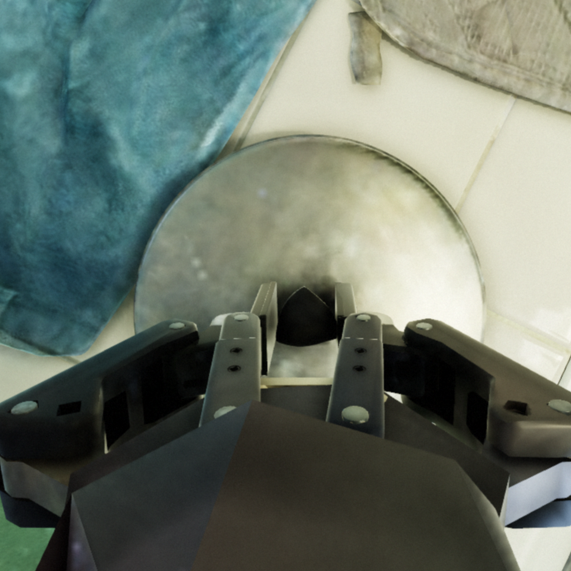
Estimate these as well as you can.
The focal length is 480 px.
[request] I need to know which of the spot at pixel (173, 482) and the spot at pixel (318, 210) is farther from the camera.
[reply] spot at pixel (318, 210)
[request] How far back from the lens is the spot at pixel (320, 440) in centimeters?
[reply] 6.5
[request] What's the distance from my viewpoint to the spot at pixel (360, 28) in centimeters?
[reply] 22.3
[request] farther from camera: the spot at pixel (138, 466) or the spot at pixel (466, 206)?
[reply] spot at pixel (466, 206)
[request] Could you estimate how far the spot at pixel (429, 135) is from the camera in centimeters?
[reply] 22.6
